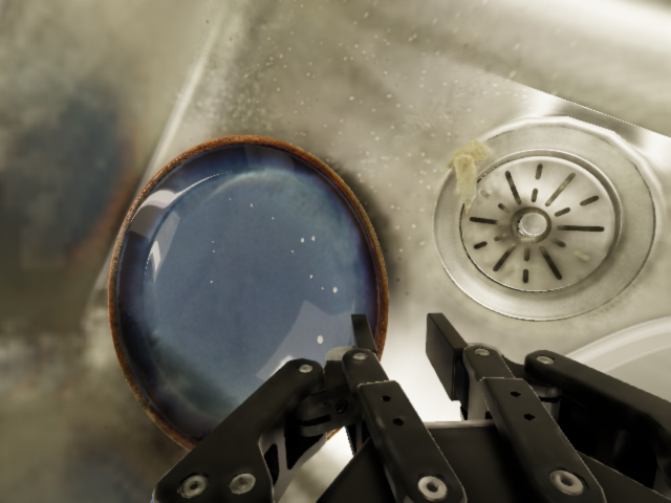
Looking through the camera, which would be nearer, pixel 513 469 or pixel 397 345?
pixel 513 469

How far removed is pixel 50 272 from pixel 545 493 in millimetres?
318

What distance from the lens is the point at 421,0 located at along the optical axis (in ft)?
0.75

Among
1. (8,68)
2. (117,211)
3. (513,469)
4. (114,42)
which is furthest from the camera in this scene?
(117,211)

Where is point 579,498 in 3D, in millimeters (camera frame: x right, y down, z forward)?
(43, 44, 64)

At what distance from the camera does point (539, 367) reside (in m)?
0.11

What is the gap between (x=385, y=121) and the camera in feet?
0.80

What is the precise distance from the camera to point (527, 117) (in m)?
0.22

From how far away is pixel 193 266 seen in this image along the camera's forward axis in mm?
273

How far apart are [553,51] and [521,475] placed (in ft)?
0.73

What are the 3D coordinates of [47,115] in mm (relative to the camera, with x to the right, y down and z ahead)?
(-170, -80, 214)

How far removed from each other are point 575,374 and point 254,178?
0.711ft

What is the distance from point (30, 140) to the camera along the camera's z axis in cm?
21.3

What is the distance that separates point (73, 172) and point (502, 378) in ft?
0.91

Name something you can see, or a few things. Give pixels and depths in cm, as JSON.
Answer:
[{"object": "metal sink strainer", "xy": [531, 232], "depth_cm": 21.7}]

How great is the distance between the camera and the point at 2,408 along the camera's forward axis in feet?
0.80

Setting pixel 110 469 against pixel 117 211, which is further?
pixel 117 211

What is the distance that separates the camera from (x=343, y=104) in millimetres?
252
